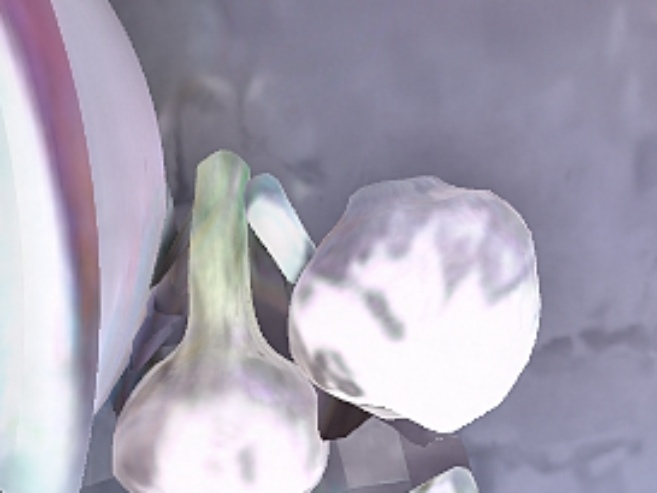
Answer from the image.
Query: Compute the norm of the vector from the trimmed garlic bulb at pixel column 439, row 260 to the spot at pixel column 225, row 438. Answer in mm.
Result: 53 mm
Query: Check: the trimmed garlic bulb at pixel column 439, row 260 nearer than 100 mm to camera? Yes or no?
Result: No
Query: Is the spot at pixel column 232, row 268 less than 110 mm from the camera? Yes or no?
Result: No
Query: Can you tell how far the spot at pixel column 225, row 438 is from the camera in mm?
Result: 230 mm
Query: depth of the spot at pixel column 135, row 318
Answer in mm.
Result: 251 mm
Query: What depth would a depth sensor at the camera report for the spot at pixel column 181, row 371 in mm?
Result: 239 mm
